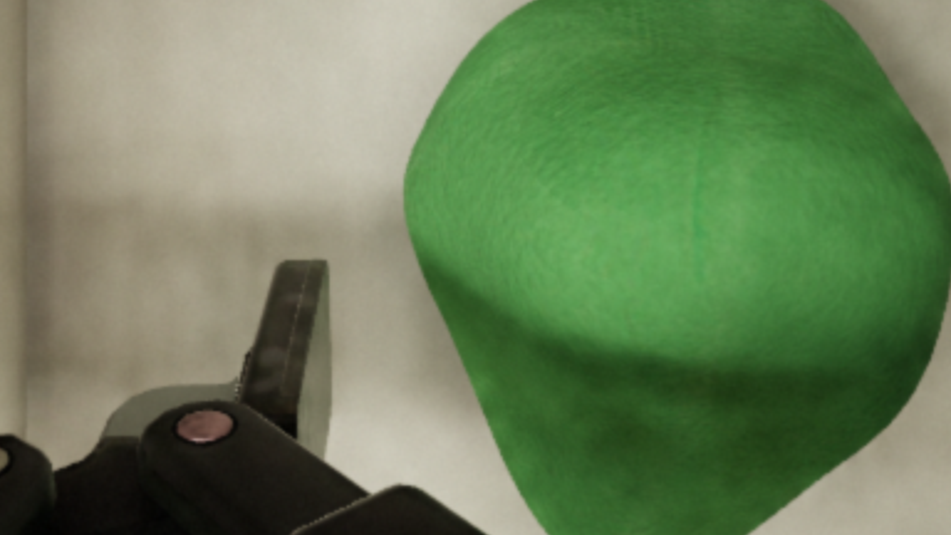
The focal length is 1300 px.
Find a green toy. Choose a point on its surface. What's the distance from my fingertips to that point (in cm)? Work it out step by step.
Where the fingertips would meet: at (658, 287), depth: about 17.1 cm
Green toy: at (679, 214), depth: about 12.8 cm
Forward = object depth - fingertip depth = 12.8 - 17.1 = -4.3 cm
Right of the fingertips: about -0.7 cm
Down from the fingertips: about -1.2 cm
Total distance = sqrt(forward^2 + right^2 + down^2) = sqrt((-4.3)^2 + (-0.7)^2 + (-1.2)^2) = 4.5 cm
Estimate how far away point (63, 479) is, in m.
0.12
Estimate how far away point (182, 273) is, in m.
0.20
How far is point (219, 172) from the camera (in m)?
0.20
